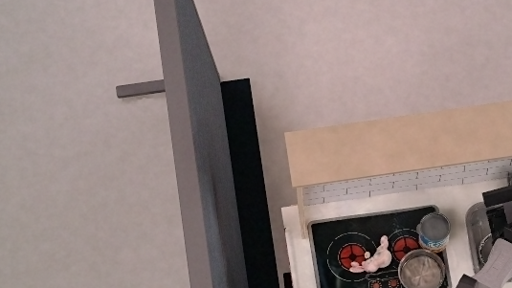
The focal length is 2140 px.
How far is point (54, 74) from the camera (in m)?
5.393
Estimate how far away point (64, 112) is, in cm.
535.5
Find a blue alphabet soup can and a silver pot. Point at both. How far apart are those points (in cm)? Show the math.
Blue alphabet soup can: at (423, 242), depth ~ 444.9 cm
Silver pot: at (412, 272), depth ~ 446.7 cm
Offset in the image plane ~ 6.6 cm
Depth offset = 446.7 - 444.9 = 1.8 cm
Distance = sqrt(offset in the image plane**2 + depth offset**2) = sqrt(6.6**2 + 1.8**2) = 6.8 cm
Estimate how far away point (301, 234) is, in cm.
447.6
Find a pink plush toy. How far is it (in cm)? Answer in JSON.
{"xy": [385, 258], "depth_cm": 445.0}
